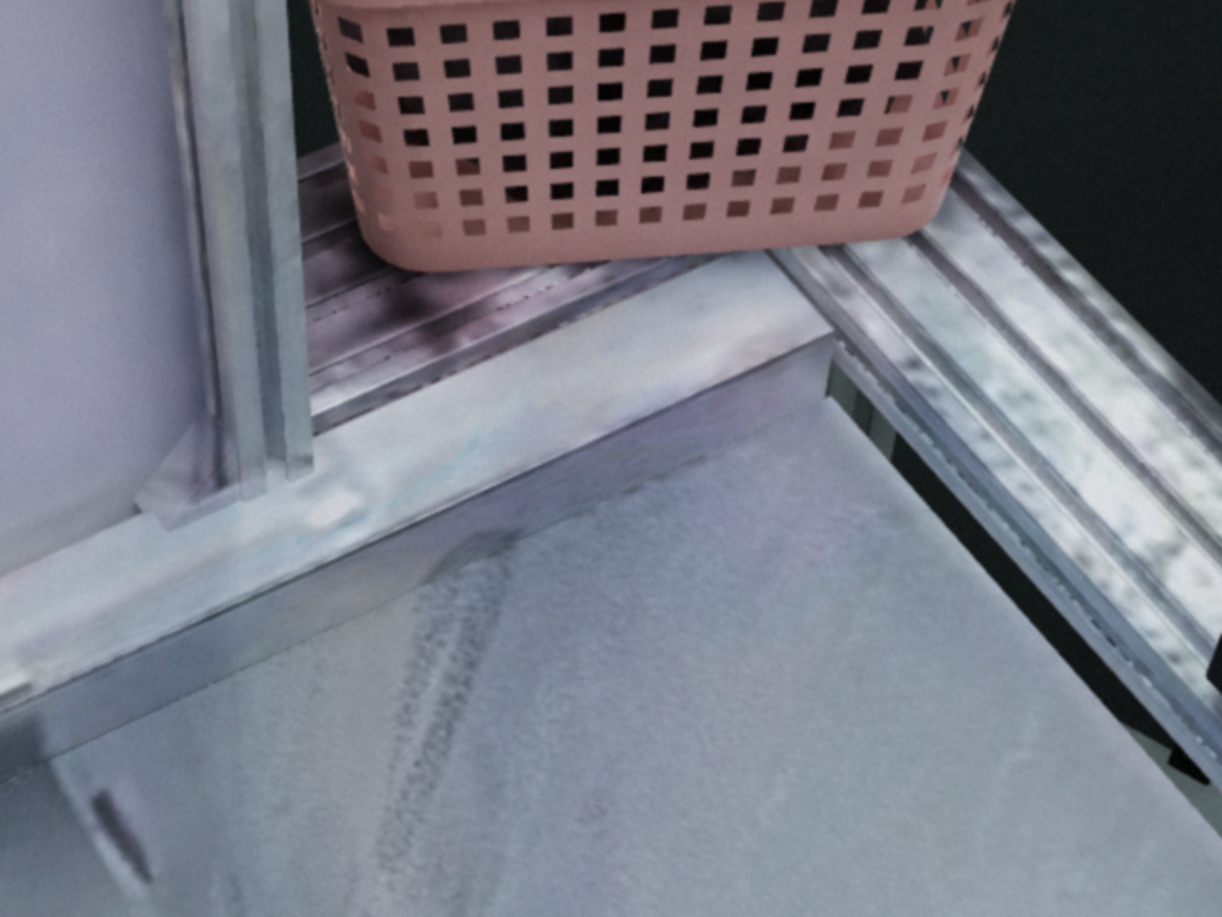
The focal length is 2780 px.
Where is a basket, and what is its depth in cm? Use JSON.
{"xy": [847, 198], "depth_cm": 102.4}
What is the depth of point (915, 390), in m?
1.006
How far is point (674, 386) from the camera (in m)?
1.020
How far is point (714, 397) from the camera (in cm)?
102.5
